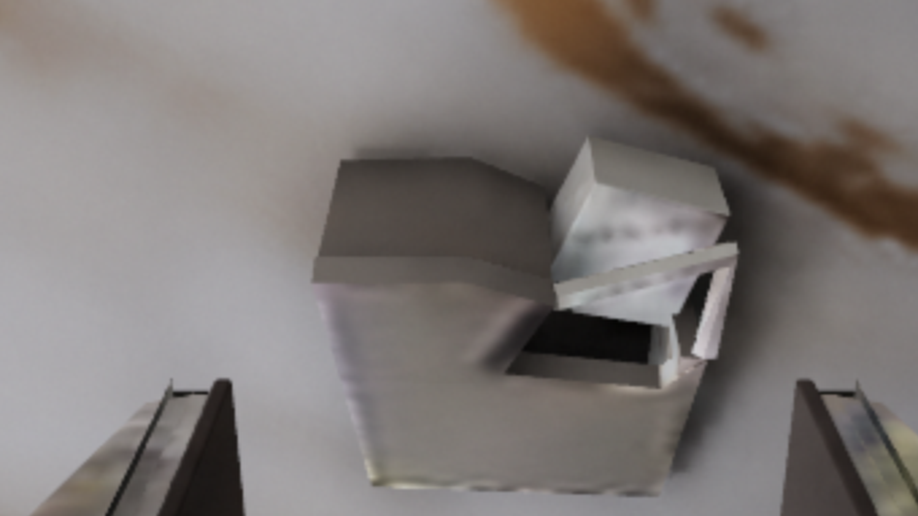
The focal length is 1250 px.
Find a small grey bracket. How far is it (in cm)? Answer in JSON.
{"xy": [452, 395], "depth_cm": 16.9}
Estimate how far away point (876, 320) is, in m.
0.187
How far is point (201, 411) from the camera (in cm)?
11.5
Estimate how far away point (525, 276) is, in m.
0.148
